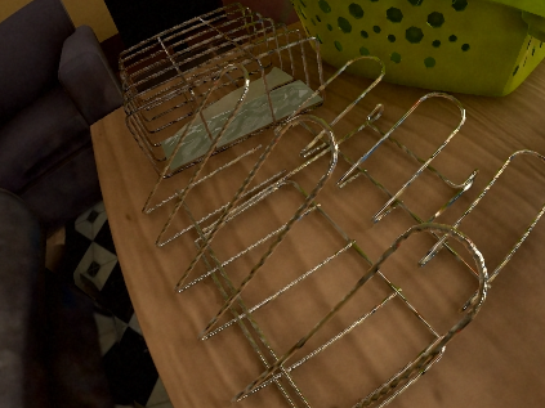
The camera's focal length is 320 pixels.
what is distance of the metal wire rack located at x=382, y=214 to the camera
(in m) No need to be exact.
Its depth is about 0.16 metres.
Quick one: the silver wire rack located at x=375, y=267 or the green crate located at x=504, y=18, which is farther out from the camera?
The more distant is the green crate.
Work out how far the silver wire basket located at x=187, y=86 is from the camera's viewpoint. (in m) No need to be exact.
The camera is 0.17 metres from the silver wire basket located at x=187, y=86.
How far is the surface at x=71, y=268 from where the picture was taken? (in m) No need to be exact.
Roughly 1.09 metres.
